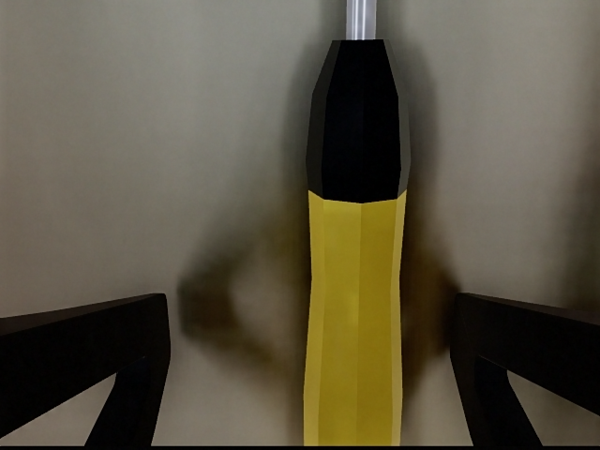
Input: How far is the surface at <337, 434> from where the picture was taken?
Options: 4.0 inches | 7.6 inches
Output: 4.0 inches
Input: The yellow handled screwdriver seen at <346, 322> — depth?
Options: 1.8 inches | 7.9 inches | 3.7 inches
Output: 3.7 inches
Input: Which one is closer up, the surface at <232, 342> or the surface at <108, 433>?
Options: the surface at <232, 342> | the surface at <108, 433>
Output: the surface at <108, 433>
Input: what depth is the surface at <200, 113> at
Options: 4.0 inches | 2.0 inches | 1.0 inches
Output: 4.0 inches
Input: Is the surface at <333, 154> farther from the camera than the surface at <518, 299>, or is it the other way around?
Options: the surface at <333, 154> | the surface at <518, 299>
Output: the surface at <518, 299>
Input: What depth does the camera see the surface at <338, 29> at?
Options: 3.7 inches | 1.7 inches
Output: 3.7 inches
